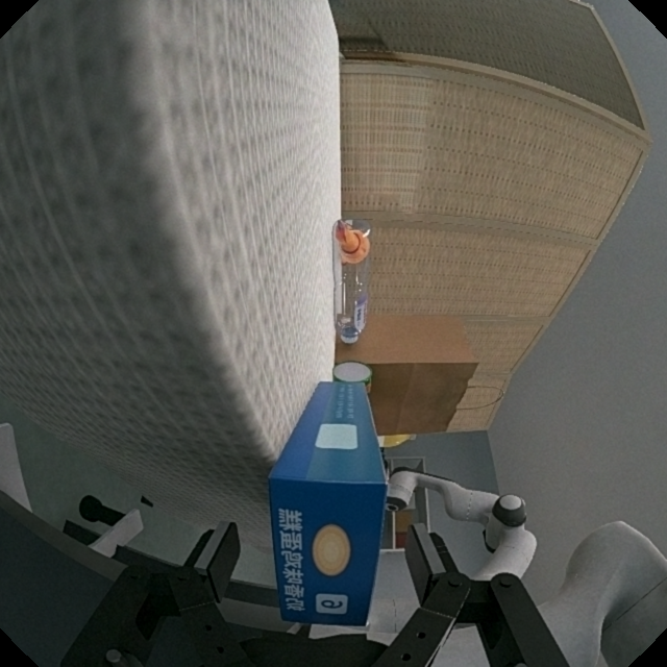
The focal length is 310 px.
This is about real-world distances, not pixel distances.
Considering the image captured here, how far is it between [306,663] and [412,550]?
0.245 ft

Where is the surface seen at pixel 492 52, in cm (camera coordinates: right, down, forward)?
(40.2, -71.0, 46.5)

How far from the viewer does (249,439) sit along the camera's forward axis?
9.6 cm

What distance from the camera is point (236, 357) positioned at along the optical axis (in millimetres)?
74

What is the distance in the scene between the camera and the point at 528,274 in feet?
3.27

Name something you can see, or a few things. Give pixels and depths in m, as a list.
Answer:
- clear water bottle (347, 324): 0.514 m

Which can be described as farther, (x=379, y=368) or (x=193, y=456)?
(x=379, y=368)

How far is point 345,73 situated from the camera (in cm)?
52.4

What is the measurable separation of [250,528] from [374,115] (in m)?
0.83

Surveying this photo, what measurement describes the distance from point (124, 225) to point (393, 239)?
3.179ft

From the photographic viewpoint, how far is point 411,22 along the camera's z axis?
1.571 feet

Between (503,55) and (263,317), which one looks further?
(503,55)

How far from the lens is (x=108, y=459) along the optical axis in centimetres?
14.1

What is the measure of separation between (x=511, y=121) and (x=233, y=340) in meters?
0.88

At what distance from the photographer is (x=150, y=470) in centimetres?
14.2

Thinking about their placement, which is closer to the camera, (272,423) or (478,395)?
(272,423)

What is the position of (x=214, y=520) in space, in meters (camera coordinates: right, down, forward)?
(-0.113, 0.177, 0.238)

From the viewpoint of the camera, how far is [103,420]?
3.72 inches
